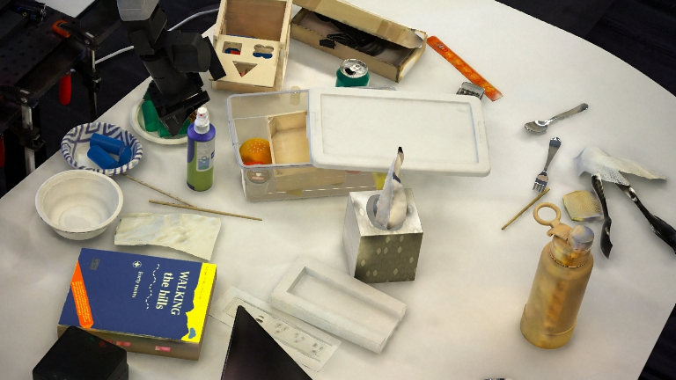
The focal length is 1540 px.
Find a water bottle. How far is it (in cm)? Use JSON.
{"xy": [554, 310], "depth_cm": 260.0}
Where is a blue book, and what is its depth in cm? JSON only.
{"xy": [180, 300], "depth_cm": 262.1}
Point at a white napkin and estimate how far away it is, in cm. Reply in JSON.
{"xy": [184, 233], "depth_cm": 277.0}
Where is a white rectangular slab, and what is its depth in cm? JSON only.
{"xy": [307, 282], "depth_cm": 272.2}
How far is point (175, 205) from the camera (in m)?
2.834
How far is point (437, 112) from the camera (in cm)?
290.3
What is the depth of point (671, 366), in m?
3.639
